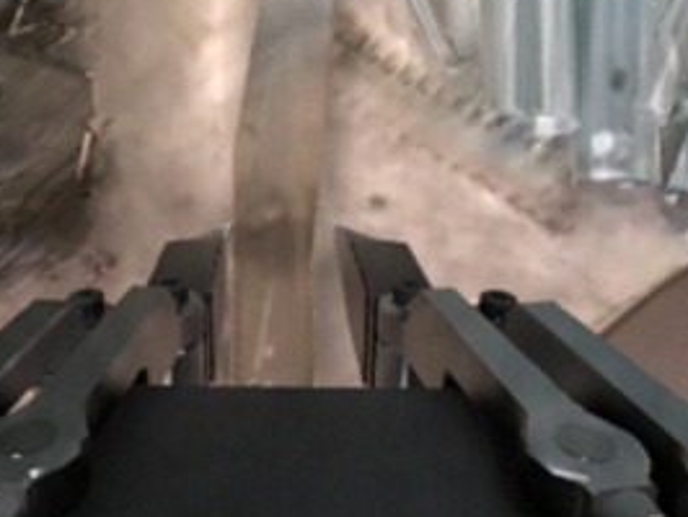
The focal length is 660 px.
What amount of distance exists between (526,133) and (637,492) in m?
0.139

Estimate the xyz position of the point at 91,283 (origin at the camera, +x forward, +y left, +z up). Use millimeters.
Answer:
(173, 68, -5)

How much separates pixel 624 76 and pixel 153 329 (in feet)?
0.454

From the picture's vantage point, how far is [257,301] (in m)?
0.170

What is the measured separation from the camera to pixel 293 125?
0.570 feet

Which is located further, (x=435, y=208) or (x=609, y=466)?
(x=435, y=208)

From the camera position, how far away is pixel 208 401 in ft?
0.264

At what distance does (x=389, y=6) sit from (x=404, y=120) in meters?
0.034

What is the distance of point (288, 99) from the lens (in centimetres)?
17.4

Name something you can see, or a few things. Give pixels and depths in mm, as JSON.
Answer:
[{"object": "flat strip", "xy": [296, 21], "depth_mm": 175}]

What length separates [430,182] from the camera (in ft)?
0.607

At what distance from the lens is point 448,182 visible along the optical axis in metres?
0.186

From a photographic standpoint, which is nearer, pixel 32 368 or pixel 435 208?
pixel 32 368

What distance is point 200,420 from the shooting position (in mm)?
77

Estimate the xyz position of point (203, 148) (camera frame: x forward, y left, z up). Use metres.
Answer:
(0.180, 0.040, 0.032)

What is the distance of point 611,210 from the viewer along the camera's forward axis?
0.621ft

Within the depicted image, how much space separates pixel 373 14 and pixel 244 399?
0.138 meters
